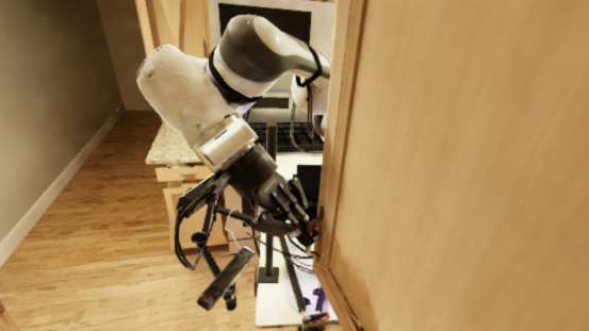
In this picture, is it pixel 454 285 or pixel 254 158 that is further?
pixel 254 158

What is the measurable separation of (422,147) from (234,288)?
61.1 centimetres

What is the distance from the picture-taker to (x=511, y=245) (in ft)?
0.57

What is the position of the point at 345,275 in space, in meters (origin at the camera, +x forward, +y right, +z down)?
(0.431, 0.079, 0.166)

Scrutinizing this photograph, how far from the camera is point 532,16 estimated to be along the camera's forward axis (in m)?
0.15

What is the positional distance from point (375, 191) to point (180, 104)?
0.28 meters

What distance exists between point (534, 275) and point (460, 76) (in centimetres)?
13.8

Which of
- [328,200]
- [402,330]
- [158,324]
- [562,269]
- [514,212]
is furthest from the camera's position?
[158,324]

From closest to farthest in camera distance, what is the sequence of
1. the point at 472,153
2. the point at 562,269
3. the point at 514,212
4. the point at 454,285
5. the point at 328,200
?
the point at 562,269
the point at 514,212
the point at 472,153
the point at 454,285
the point at 328,200

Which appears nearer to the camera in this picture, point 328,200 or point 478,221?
point 478,221

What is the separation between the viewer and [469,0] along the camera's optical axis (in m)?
0.19

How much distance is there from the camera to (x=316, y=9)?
74.17 inches

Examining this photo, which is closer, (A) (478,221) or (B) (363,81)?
(A) (478,221)

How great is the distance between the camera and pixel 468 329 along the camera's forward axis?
0.22 metres

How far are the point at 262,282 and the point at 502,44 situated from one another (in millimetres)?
1145

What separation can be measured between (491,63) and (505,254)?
4.90 inches

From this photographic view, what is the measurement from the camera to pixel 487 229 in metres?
0.19

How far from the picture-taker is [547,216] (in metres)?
0.15

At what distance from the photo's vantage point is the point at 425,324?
266 mm

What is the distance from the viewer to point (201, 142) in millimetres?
423

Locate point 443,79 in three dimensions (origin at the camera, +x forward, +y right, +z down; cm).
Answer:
(21.5, 11.3, -6.5)

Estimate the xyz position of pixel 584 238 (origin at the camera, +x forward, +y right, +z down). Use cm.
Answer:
(13.7, 15.0, 3.8)

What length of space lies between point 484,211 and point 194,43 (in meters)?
2.10
